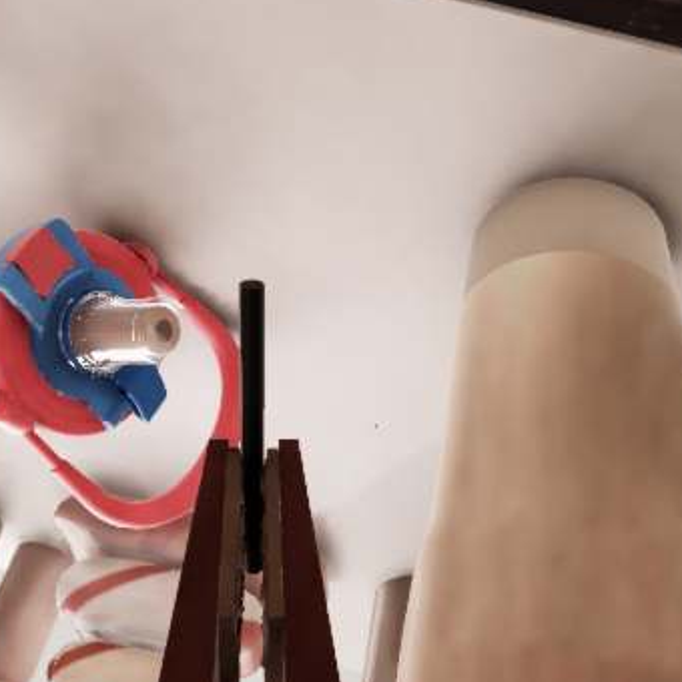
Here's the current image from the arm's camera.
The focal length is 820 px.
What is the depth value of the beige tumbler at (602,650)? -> 181 mm
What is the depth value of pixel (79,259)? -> 323 mm
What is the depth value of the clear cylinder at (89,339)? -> 317 mm
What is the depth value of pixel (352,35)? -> 274 mm
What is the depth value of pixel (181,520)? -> 521 mm
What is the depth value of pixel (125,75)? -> 299 mm
